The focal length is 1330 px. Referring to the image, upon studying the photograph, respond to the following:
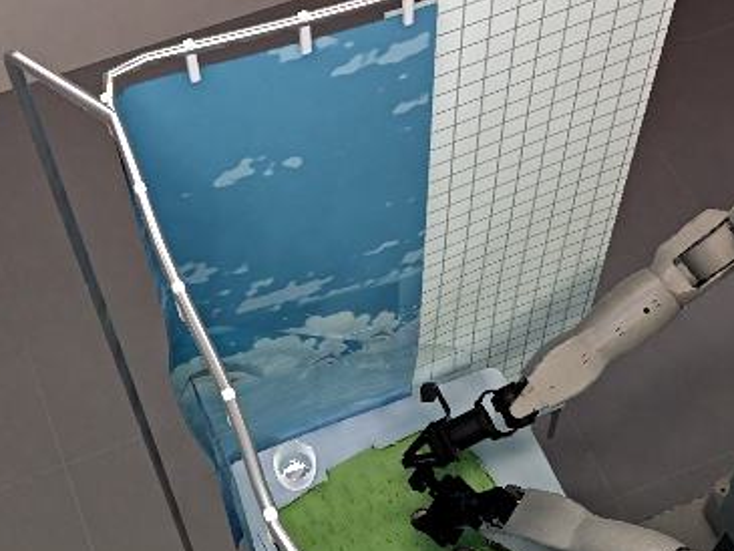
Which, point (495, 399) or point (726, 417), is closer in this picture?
point (495, 399)

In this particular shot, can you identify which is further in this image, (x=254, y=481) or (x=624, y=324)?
(x=624, y=324)

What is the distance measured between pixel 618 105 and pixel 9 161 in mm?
2192

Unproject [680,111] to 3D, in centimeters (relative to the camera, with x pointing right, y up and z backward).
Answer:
(88.9, 46.4, -379.8)

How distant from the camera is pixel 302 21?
61.51 inches

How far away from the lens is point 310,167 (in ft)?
5.96

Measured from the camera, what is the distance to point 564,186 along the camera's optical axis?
216.0cm

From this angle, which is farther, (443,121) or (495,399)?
(495,399)

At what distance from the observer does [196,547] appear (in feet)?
10.27

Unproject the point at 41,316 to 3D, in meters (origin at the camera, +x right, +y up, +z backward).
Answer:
(-0.851, -0.108, -3.465)

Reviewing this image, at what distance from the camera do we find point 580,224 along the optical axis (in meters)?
2.29

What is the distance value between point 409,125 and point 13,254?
2025 mm

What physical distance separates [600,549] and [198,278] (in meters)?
0.72

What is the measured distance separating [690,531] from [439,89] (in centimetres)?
149.3

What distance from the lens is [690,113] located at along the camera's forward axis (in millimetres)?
3794

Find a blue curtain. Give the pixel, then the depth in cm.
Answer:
(192, 417), 228.6 cm

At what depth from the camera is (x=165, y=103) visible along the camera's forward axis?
161.6cm

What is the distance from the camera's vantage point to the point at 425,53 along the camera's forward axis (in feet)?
5.59
